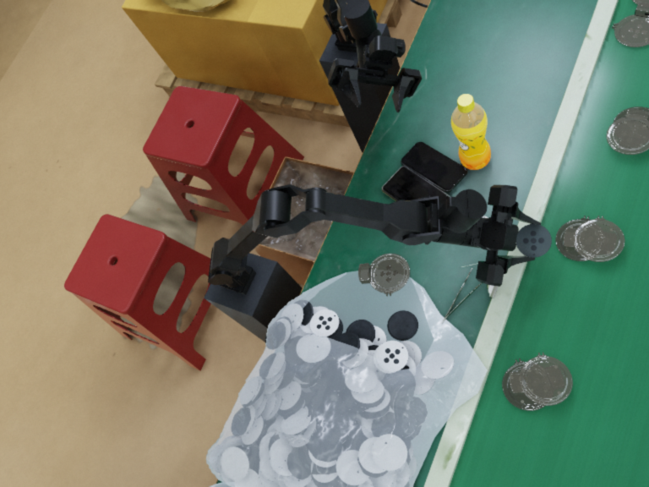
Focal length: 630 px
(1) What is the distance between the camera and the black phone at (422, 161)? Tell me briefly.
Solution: Around 1.45 meters.
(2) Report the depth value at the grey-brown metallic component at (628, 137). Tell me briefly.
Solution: Somewhere near 1.33 meters.
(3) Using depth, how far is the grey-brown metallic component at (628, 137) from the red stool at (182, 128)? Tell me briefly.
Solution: Straight line: 1.36 meters.
